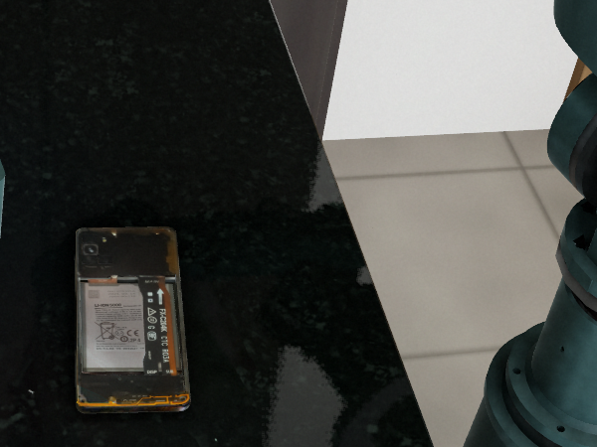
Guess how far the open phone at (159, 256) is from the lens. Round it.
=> Approximately 0.93 metres.
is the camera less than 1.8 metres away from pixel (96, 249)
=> Yes
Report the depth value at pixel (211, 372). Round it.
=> It's about 0.87 metres away.
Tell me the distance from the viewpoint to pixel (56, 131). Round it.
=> Roughly 1.02 metres.
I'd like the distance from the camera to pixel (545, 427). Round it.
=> I'd say 1.02 metres.
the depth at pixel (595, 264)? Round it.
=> I'd say 0.94 metres.
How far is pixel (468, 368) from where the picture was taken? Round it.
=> It's roughly 2.00 metres from the lens.
